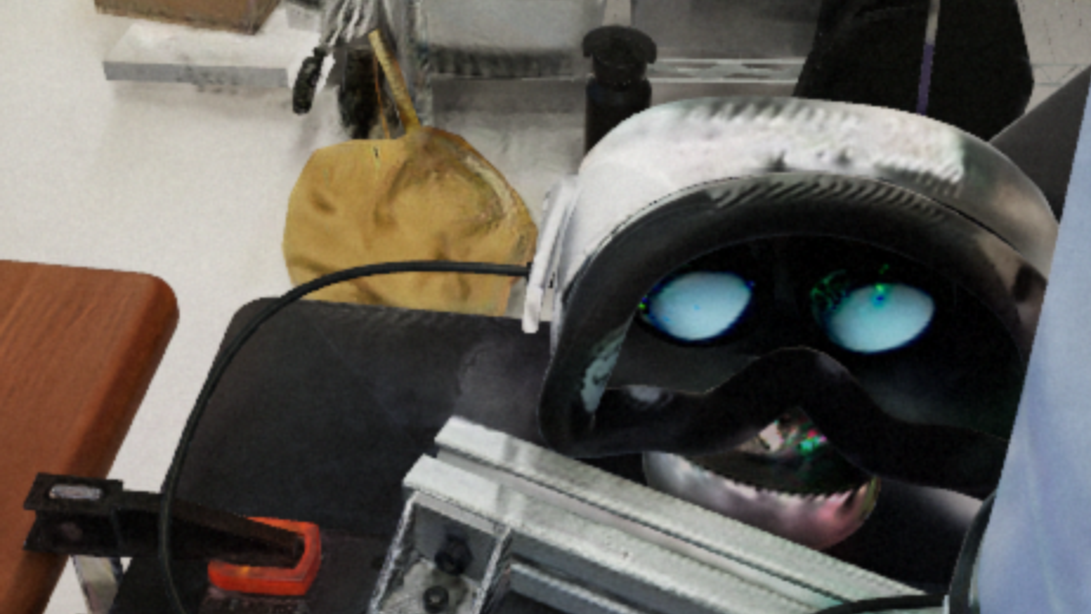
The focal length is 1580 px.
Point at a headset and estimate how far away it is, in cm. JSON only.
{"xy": [900, 282], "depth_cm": 57.4}
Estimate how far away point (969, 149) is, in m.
0.59
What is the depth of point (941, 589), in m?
0.60
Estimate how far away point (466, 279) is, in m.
1.76
